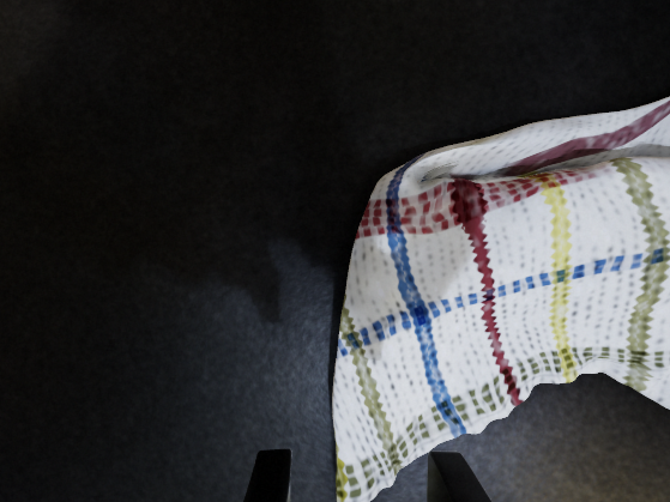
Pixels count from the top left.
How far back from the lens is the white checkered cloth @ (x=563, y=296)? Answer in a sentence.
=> Relative to the camera, the white checkered cloth @ (x=563, y=296) sits at a depth of 117 mm.
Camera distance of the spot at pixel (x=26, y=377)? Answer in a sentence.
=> From the viewpoint of this photo, the spot at pixel (x=26, y=377) is 136 mm away.
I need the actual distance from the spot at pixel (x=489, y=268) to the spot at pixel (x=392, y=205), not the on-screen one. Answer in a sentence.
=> The actual distance between the spot at pixel (x=489, y=268) and the spot at pixel (x=392, y=205) is close to 45 mm.
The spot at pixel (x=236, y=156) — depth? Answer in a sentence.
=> The distance between the camera and the spot at pixel (x=236, y=156) comes out to 137 mm.
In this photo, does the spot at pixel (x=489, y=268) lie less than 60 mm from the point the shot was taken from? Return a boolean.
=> false
